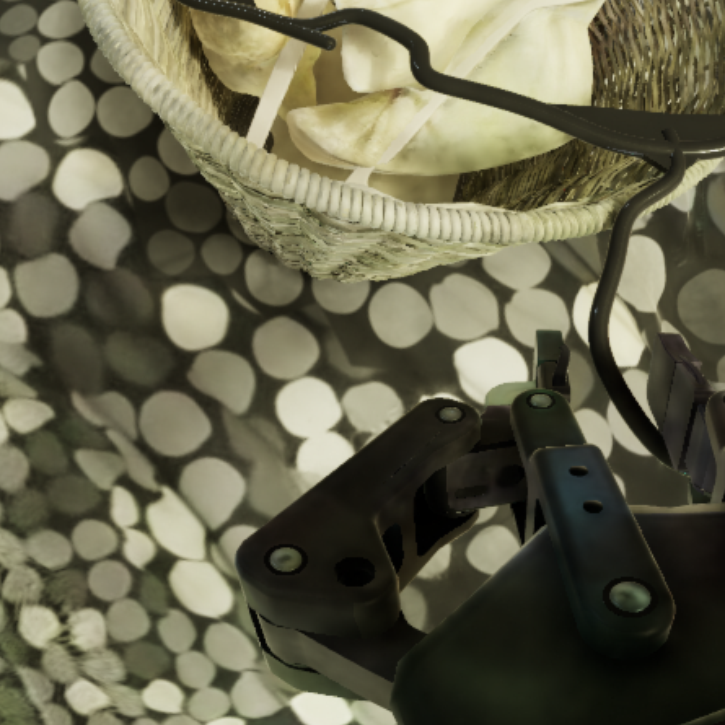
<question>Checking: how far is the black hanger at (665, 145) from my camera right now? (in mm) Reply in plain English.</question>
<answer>The camera sees the black hanger at (665, 145) at a depth of 166 mm.</answer>
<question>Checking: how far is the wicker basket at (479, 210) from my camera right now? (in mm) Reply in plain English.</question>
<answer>The camera sees the wicker basket at (479, 210) at a depth of 164 mm.</answer>
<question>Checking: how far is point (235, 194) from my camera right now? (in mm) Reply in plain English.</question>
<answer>The camera sees point (235, 194) at a depth of 244 mm.</answer>
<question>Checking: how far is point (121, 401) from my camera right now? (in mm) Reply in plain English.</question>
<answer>The camera sees point (121, 401) at a depth of 370 mm.</answer>
